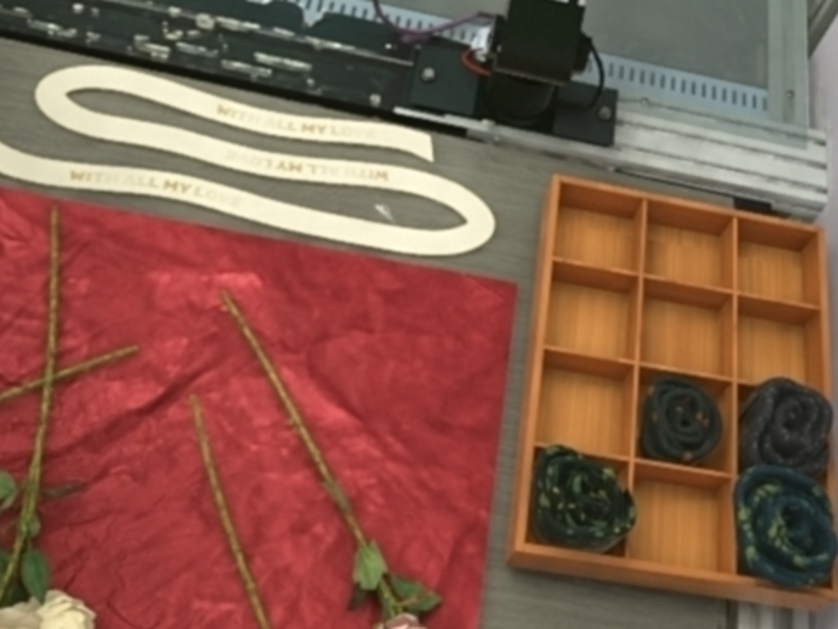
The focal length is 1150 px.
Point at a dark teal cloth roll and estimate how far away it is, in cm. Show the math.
Position in the image: (795, 520)
Endpoints: (781, 467), (790, 588)
Span in the image = √((790 - 781)² + (588 - 467)²) = 121 px
Actual span ≈ 9.3 cm
Depth = focal length × actual span / span in the image = 1150 × 9.3 / 121 = 88.4 cm
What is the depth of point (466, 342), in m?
0.98
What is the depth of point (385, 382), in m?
0.95
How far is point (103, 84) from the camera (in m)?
1.03
